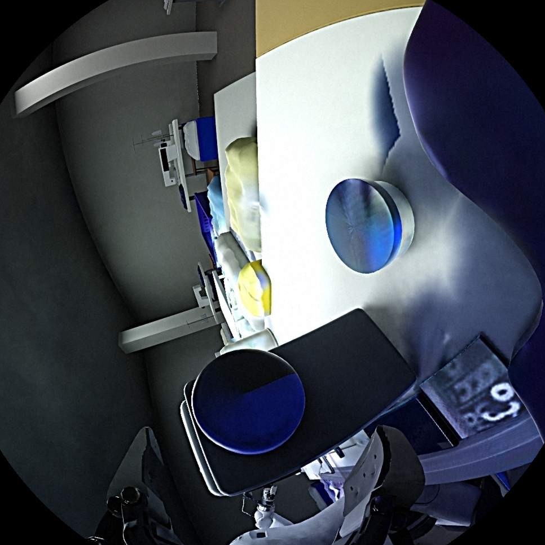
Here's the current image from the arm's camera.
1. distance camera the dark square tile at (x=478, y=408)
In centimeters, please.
9.7 cm or so.
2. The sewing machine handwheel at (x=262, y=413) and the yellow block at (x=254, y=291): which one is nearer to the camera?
The sewing machine handwheel is closer.
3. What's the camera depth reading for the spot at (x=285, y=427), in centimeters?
Looks like 10.4 cm.
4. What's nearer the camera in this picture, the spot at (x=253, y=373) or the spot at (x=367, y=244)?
The spot at (x=253, y=373) is nearer the lens.
